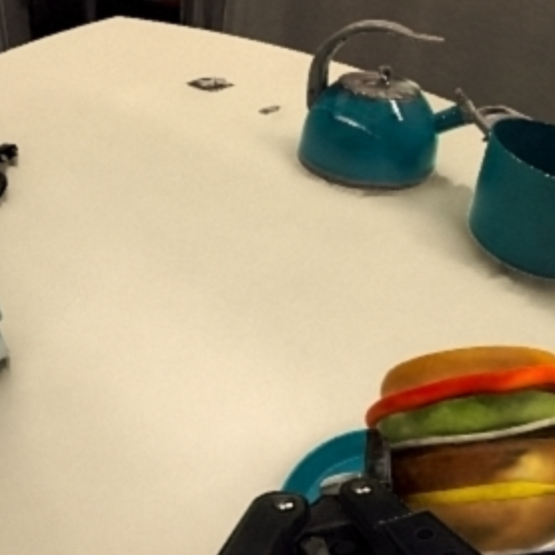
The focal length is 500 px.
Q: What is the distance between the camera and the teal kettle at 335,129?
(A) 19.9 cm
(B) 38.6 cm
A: (B)
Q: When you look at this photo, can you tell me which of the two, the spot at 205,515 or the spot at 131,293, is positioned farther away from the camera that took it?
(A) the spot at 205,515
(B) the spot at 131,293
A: (B)
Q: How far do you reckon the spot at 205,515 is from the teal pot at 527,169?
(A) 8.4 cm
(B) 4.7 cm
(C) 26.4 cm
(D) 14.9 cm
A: (C)
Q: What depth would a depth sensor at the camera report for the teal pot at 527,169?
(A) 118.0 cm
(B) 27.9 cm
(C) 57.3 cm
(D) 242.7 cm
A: (B)
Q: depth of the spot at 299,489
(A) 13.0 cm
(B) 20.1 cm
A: (B)
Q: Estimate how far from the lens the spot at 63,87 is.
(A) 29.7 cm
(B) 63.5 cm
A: (B)
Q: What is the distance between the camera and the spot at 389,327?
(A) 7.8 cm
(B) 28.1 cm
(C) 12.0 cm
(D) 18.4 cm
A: (B)
